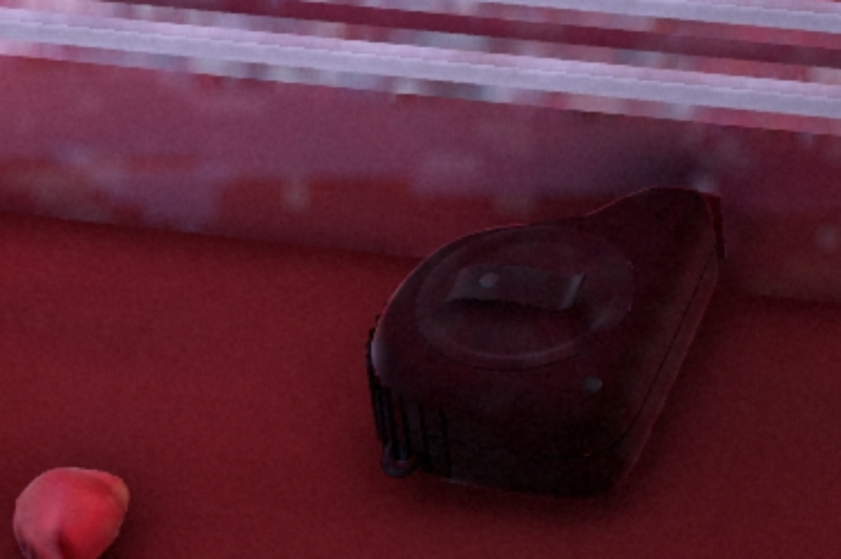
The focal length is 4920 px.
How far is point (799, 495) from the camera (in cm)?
101.8
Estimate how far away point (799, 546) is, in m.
1.005
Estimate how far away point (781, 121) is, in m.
1.052
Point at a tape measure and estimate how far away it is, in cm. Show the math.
Pixel: (526, 401)
Edges: (366, 343), (691, 343)
Size in the image = 691 - 366 = 325 px
Physical size ≈ 7.1 cm
Depth = focal length × physical size / size in the image = 4920 × 7.1 / 325 = 107.5 cm
